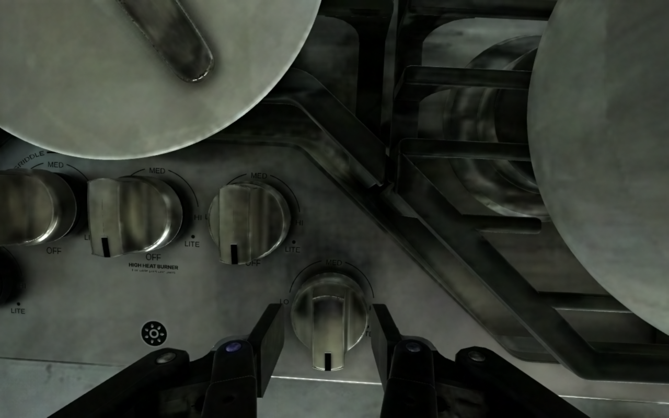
**Question:** Looking at this photo, what's the depth of the stove knob at (339, 308), in cm? Format: JSON
**Answer:** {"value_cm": 13.5}

**Question:** In this picture, how far from the camera is point (174, 281), in cm? Format: JSON
**Answer:** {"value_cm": 17.5}

**Question:** From where this photo was taken, how far away is the hob grate at (370, 157), in cm? Format: JSON
**Answer:** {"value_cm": 14.0}

**Question:** Is point (627, 24) in excess of 16 cm from the lens? Format: JSON
**Answer:** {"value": false}

**Question:** Is point (292, 124) nearer to the point the photo was taken from than point (396, 337)? Format: JSON
**Answer:** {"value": false}

**Question:** Check whether point (207, 119) lies at a greater depth than point (660, 137). Format: JSON
**Answer:** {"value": true}

